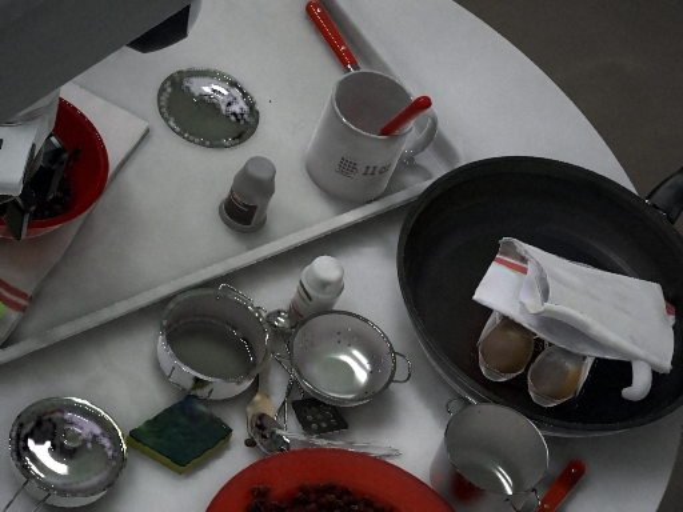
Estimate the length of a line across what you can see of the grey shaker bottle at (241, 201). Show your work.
Real size ≈ 3.9 cm
Opposite edges: (226, 196), (266, 210)
Size in pixels = √((266 - 226)² + (210 - 196)²) = 42 px
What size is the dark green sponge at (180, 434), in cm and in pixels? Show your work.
Real size ≈ 6.9 cm
Opposite edges: (149, 457), (212, 413)
Size in pixels = √((212 - 149)² + (457 - 413)²) = 77 px
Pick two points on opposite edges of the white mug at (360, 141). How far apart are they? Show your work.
Real size ≈ 12.4 cm
Opposite edges: (322, 190), (404, 86)
Size in pixels = √((404 - 322)² + (190 - 86)²) = 132 px
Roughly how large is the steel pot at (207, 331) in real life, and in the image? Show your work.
Real size ≈ 10.1 cm
Opposite edges: (157, 353), (270, 333)
Size in pixels = √((270 - 157)² + (353 - 333)²) = 115 px
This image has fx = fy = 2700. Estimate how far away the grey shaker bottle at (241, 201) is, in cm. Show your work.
Depth = focal length · real size / size in pixels = 2700 · 3.9 / 42 = 250.7 cm
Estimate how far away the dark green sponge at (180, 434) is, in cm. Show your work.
Depth = focal length · real size / size in pixels = 2700 · 6.9 / 77 = 241.9 cm
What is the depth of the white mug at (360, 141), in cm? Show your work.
Depth = focal length · real size / size in pixels = 2700 · 12.4 / 132 = 253.6 cm
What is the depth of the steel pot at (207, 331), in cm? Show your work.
Depth = focal length · real size / size in pixels = 2700 · 10.1 / 115 = 237.1 cm
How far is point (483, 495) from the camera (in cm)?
230.4
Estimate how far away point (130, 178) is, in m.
2.48
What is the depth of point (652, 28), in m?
3.88
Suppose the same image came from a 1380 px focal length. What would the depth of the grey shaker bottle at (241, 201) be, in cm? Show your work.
Depth = focal length · real size / size in pixels = 1380 · 3.9 / 42 = 128.1 cm
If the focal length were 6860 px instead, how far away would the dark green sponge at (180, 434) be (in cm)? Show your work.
Depth = focal length · real size / size in pixels = 6860 · 6.9 / 77 = 614.7 cm
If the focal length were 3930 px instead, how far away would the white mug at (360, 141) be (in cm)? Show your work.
Depth = focal length · real size / size in pixels = 3930 · 12.4 / 132 = 369.2 cm
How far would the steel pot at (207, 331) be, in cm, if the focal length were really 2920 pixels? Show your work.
Depth = focal length · real size / size in pixels = 2920 · 10.1 / 115 = 256.5 cm
